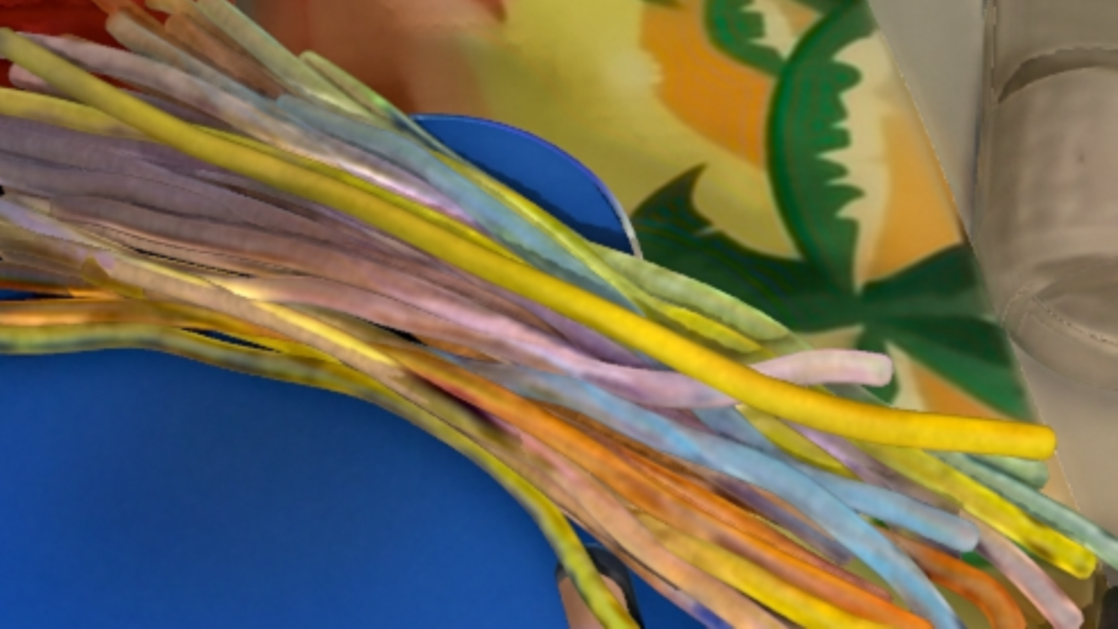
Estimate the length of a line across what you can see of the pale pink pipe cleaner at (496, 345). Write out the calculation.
Real size ≈ 14.1 cm
Opposite edges: (236, 276), (730, 407)
Apparent size = √((730 - 236)² + (407 - 276)²) = 511 px
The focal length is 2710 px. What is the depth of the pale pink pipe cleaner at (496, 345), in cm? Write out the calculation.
Depth = focal length · real size / apparent size = 2710 · 14.1 / 511 = 74.8 cm
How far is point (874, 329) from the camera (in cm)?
107.9
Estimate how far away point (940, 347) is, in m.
1.074
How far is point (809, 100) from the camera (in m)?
1.166
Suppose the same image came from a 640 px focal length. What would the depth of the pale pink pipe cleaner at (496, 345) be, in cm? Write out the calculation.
Depth = focal length · real size / apparent size = 640 · 14.1 / 511 = 17.7 cm
